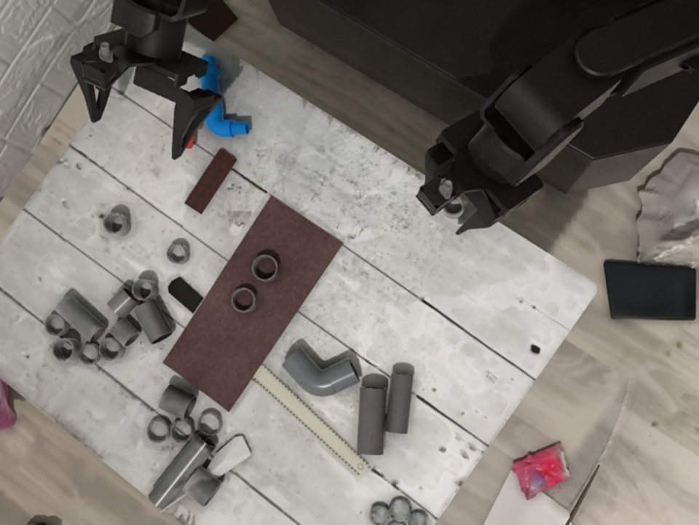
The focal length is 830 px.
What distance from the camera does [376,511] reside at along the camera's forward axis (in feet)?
2.921

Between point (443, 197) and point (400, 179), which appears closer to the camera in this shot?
point (443, 197)

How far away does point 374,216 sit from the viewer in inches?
36.71

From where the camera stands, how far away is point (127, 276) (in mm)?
956

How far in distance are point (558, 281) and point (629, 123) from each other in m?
0.204

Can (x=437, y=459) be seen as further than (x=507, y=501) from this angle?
No

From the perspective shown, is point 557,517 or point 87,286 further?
point 557,517

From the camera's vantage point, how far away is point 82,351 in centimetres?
95.0

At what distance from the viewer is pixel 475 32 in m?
0.977

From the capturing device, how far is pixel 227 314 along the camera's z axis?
93.7cm

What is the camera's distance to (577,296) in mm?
899

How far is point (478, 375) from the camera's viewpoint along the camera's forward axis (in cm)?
90.2

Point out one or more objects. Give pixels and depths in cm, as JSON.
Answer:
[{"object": "large brown sheet", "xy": [304, 252], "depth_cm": 93.4}, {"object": "long flat beige strip", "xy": [264, 378], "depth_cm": 92.4}, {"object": "pink packet", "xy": [534, 472], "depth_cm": 114.5}]

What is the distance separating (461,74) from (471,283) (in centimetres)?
24.9

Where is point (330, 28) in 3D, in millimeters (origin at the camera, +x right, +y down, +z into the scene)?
(-24, -306, 1086)

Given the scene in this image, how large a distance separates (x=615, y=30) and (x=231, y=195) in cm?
44.7

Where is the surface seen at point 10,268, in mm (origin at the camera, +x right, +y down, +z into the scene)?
(-405, 7, 973)

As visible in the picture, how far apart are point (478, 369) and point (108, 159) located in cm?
49.4
